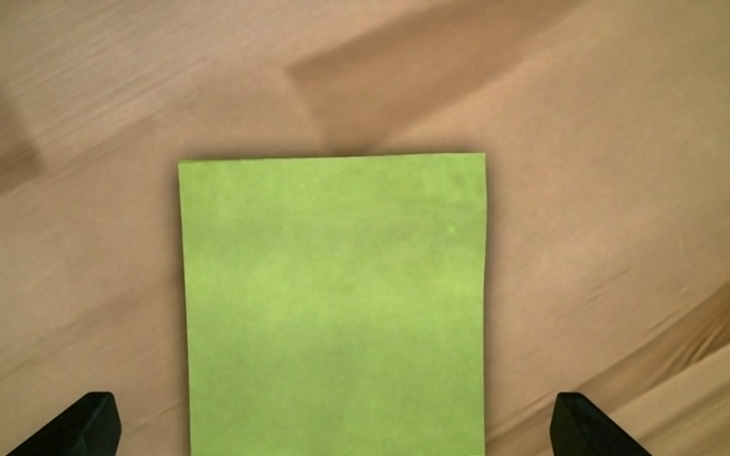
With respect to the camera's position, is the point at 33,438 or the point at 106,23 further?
the point at 106,23

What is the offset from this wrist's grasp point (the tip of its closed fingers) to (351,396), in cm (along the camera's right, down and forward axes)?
(0.2, 0.9, 4.6)

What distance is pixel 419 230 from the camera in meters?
0.154

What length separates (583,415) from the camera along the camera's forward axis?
103 millimetres

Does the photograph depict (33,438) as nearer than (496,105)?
Yes

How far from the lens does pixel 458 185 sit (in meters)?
0.152

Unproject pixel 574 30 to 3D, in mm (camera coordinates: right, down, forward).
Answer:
(58, -55, 171)

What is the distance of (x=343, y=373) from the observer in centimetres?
16.0

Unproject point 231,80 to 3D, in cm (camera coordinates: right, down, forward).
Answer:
(-3.7, -4.0, 17.0)

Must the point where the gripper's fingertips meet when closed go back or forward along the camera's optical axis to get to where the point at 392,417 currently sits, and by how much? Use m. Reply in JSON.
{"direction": "forward", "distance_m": 0.047}

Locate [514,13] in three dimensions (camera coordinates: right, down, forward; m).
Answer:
(0.041, -0.060, 0.172)

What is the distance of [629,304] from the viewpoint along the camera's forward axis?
168 mm

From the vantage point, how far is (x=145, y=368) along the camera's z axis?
166mm

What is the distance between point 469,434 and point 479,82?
9.5 centimetres

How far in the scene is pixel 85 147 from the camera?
0.169 metres

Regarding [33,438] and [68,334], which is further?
[68,334]

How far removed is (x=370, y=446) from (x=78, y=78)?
127 millimetres

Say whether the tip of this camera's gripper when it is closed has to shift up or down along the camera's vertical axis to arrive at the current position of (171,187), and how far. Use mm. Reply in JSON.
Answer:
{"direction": "up", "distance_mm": 46}

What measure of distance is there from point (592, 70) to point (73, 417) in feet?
0.494

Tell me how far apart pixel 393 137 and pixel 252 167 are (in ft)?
0.134

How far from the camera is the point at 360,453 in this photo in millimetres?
161

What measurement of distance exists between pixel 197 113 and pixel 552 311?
11.1 cm

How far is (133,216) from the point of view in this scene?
0.552 ft

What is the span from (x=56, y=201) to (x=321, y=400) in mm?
90

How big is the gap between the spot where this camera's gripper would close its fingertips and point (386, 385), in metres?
0.048
